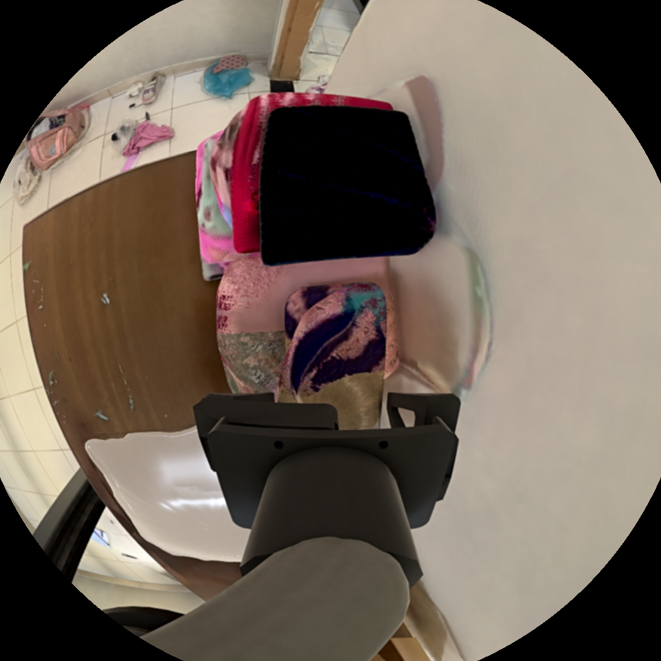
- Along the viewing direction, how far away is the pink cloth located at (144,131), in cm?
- 63.3 centimeters
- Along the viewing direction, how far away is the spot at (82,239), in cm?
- 21.3 centimeters
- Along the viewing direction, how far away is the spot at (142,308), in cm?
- 26.1 centimeters
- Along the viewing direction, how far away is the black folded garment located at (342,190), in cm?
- 14.9 centimeters
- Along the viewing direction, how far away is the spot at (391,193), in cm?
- 15.7 centimeters
